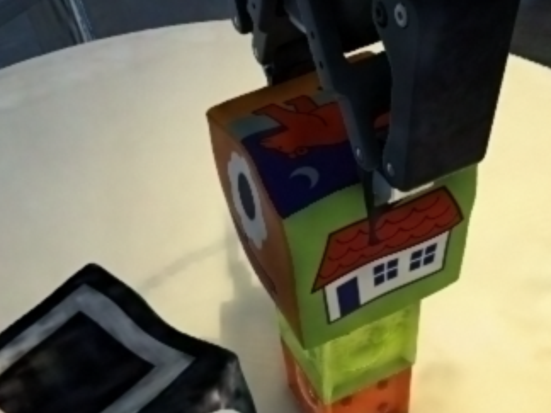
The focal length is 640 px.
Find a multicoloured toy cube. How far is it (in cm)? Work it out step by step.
Position in the image: (330, 293)
Opposite edges: (303, 74), (403, 309)
Size in the image = √((403 - 303)² + (309 - 74)²) = 255 px
Physical size ≈ 10.5 cm
Distance = focal length · physical size / size in the image = 640 · 10.5 / 255 = 26.4 cm
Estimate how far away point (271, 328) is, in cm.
43.8
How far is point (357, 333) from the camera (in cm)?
30.4
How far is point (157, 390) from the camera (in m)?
0.185
